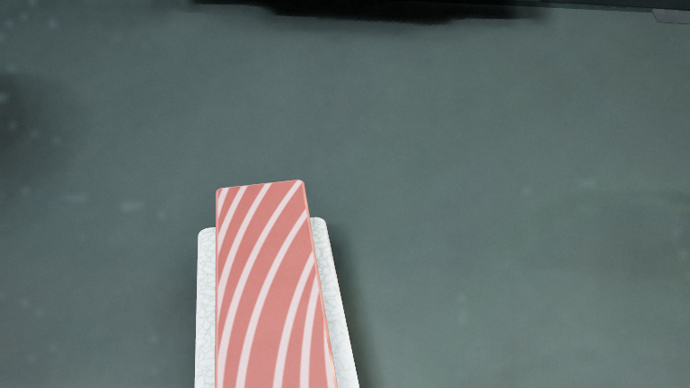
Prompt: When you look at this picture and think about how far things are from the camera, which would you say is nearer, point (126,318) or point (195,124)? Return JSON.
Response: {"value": "point (126,318)"}

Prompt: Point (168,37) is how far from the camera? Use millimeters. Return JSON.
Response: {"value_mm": 333}

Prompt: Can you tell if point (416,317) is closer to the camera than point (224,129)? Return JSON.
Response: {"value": true}

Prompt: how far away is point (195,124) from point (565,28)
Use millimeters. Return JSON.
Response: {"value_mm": 191}

